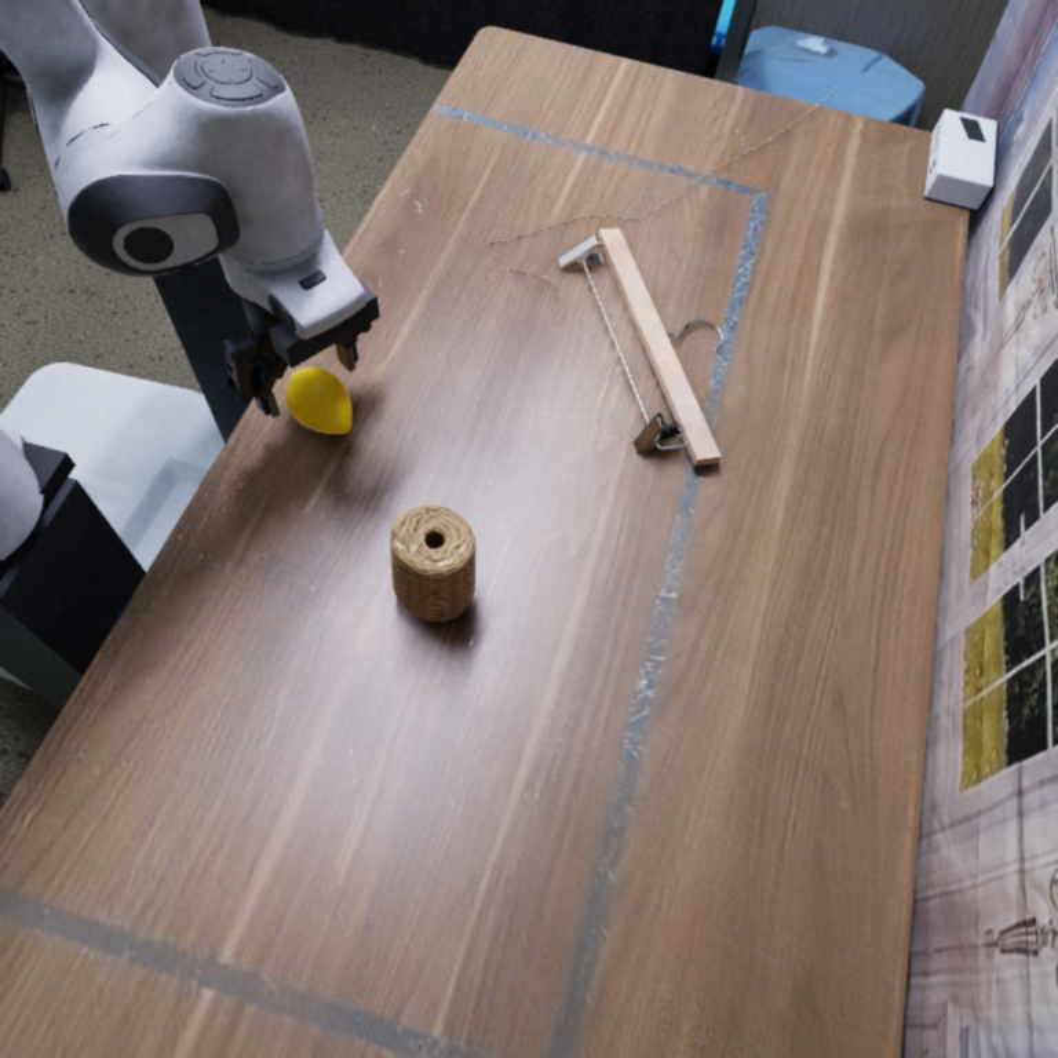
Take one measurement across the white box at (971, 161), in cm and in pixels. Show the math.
Physical size ≈ 8.7 cm
Endpoints: (928, 156), (997, 165)
Apparent size = √((997 - 928)² + (165 - 156)²) = 70 px
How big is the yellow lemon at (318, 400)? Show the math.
Physical size ≈ 6.4 cm
Endpoints: (285, 400), (349, 400)
Apparent size = 349 - 285 = 64 px
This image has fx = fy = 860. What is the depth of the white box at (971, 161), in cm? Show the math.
Distance = focal length · physical size / apparent size = 860 · 8.7 / 70 = 106.9 cm
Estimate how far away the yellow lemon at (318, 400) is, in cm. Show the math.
Distance = focal length · physical size / apparent size = 860 · 6.4 / 64 = 86.0 cm
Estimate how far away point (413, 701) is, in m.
0.756
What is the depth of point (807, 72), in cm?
214.9
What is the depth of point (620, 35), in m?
2.359
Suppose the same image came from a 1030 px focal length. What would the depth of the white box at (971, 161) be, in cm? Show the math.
Distance = focal length · physical size / apparent size = 1030 · 8.7 / 70 = 128.0 cm
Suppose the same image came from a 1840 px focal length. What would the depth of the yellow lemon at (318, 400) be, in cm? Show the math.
Distance = focal length · physical size / apparent size = 1840 · 6.4 / 64 = 184.0 cm
